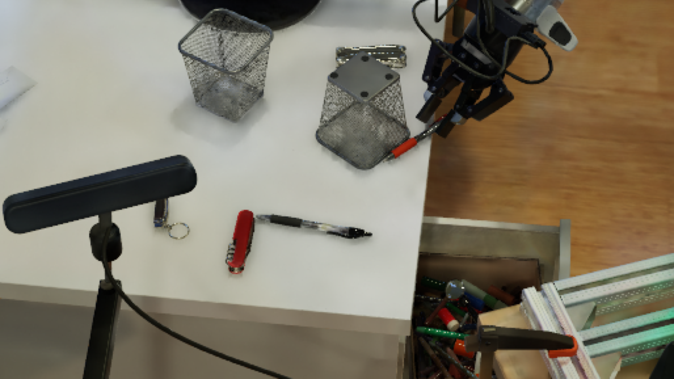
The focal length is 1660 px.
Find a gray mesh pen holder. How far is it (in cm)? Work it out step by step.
Pixel: (220, 101)
Edge pixels: (203, 108), (243, 16)
Apparent size = √((243 − 203)² + (108 − 16)²) = 100 px
Physical size ≈ 13.7 cm
Depth = focal length × physical size ÷ apparent size = 1660 × 13.7 ÷ 100 = 227.4 cm
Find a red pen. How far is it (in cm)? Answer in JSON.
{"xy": [404, 150], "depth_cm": 214.0}
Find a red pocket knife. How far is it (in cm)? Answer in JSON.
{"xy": [248, 230], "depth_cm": 202.6}
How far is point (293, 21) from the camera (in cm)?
230.5
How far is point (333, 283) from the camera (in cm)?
199.2
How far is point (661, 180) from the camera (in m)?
3.13
